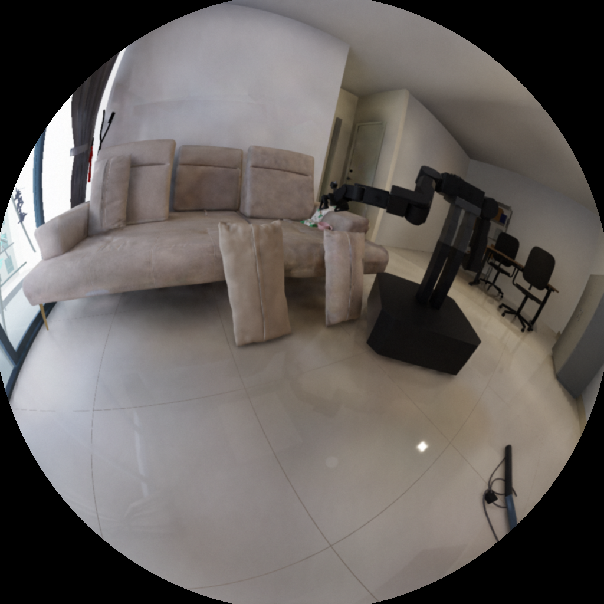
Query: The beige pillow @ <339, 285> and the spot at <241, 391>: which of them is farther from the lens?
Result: the beige pillow @ <339, 285>
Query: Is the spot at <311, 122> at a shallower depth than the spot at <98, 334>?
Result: no
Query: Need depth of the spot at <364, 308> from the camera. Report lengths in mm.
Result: 1369 mm
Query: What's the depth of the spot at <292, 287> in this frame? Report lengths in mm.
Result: 1432 mm
